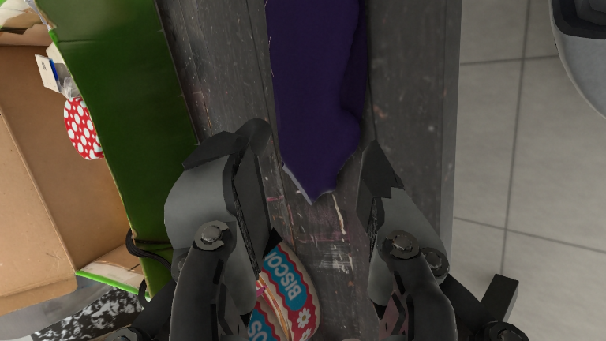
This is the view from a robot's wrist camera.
distance to the black strap seen at (141,254) minus distance to the dark purple fabric seen at (327,86):
89 millimetres
the small white box seen at (46,76) depth (from camera):
317 millimetres
the black strap seen at (141,254) distance from the dark purple fabric seen at (327,86):
233 millimetres
farther from camera (point (504,121) vs point (454,178)):
Point (504,121)
